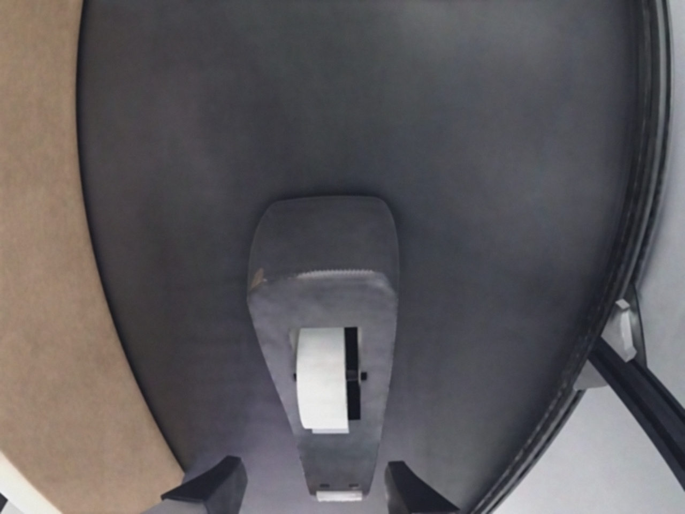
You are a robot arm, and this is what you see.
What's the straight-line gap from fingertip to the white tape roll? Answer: 4.0 cm
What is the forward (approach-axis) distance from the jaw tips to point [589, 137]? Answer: 7.3 cm
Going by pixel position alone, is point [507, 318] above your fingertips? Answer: yes
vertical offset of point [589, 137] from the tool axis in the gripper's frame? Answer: 12.6 cm up
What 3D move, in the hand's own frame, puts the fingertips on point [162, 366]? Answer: 12.1 cm left / 2.8 cm down / 11.5 cm forward
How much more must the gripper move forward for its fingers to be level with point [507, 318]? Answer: 10.3 cm
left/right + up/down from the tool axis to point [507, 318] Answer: 11.1 cm right / 1.4 cm up
